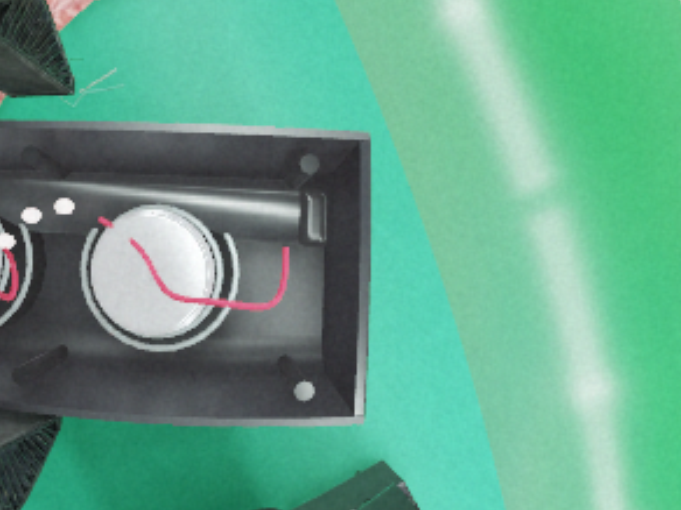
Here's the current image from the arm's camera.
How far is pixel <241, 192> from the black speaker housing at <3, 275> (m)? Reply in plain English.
Roughly 0.096 m in a straight line.
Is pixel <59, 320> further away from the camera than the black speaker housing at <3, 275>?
Yes.
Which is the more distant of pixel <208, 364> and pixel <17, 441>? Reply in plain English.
Pixel <208, 364> lies farther out.
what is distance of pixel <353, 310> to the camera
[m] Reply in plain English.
Approximately 0.171 m.
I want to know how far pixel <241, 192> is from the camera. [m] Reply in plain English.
It's 0.194 m away.
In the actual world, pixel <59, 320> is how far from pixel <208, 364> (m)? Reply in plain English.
It's about 0.064 m.
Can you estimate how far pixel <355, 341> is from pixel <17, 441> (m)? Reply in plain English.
Estimated: 0.106 m.
